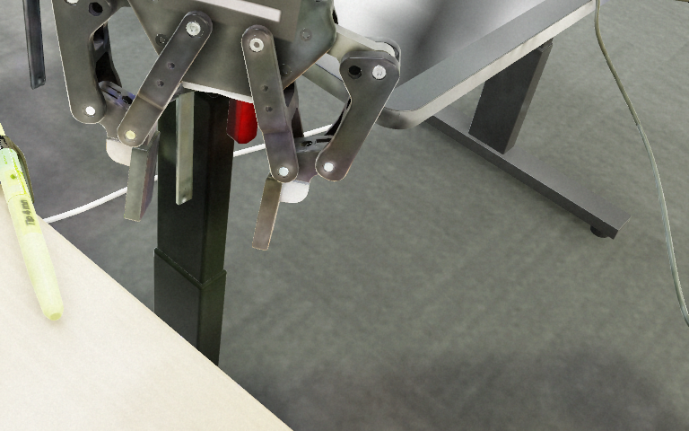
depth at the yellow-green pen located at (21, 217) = 451 millimetres
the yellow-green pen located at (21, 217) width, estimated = 13 millimetres
